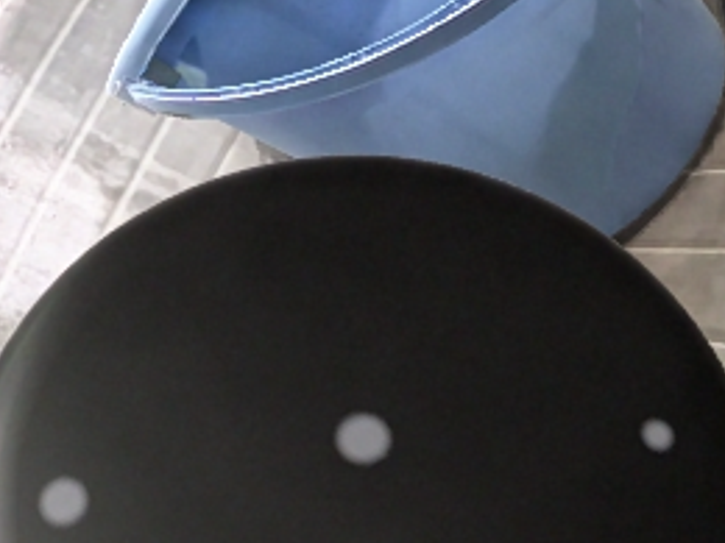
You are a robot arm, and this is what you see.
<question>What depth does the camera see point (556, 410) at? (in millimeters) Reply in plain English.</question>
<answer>The camera sees point (556, 410) at a depth of 60 mm.</answer>
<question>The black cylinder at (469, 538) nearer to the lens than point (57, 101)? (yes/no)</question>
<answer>yes</answer>
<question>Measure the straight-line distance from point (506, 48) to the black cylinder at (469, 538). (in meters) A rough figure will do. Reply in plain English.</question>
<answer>Between point (506, 48) and the black cylinder at (469, 538), the distance is 0.47 m.</answer>
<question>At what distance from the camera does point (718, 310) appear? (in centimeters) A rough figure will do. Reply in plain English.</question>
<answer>In this image, the depth of point (718, 310) is roughly 48 cm.</answer>
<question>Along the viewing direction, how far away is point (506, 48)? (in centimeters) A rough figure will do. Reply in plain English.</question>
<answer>Measured from the camera, point (506, 48) is 49 cm away.</answer>
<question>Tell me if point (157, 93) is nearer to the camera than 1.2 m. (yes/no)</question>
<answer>yes</answer>
